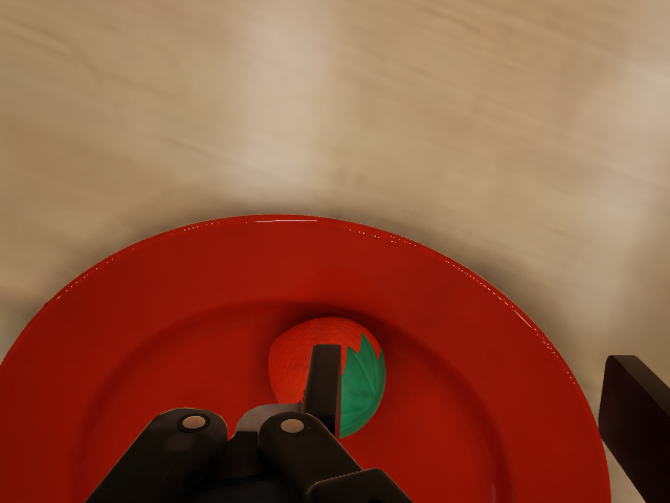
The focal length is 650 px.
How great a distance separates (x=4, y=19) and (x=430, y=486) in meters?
0.251

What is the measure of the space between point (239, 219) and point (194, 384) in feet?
0.272

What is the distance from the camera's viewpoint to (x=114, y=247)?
25.9 centimetres

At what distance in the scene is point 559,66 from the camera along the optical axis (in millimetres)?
233

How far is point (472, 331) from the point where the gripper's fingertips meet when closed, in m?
0.079

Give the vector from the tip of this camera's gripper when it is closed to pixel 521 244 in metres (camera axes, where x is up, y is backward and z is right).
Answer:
(0.033, -0.088, 0.040)

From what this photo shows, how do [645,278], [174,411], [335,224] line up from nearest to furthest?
[174,411] < [335,224] < [645,278]

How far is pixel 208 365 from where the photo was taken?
10.55 inches

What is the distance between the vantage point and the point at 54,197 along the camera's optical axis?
0.837 ft

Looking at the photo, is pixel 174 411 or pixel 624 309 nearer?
pixel 174 411

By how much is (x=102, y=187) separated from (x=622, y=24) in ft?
0.663

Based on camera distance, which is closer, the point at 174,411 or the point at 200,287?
the point at 174,411

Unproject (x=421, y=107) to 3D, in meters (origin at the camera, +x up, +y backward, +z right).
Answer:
(0.053, -0.239, 0.032)

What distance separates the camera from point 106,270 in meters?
0.236

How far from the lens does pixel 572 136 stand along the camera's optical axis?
23.9 centimetres

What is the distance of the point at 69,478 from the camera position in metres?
0.273

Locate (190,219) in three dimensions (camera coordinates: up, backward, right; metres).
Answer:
(0.013, -0.255, -0.057)

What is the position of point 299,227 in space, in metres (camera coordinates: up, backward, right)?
(0.008, -0.228, -0.012)

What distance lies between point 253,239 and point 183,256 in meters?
0.027

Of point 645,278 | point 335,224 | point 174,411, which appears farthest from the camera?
point 645,278

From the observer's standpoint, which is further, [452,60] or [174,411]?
[452,60]

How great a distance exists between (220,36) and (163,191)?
6.3 centimetres

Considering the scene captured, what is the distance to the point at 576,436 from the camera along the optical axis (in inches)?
9.68

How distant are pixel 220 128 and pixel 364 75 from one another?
0.058 metres

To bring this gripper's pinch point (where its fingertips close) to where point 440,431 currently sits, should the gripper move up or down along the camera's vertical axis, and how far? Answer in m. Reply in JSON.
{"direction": "down", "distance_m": 0.045}

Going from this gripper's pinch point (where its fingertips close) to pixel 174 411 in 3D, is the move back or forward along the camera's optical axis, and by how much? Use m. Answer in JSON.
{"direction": "back", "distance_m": 0.051}

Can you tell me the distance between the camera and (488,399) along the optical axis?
0.827ft
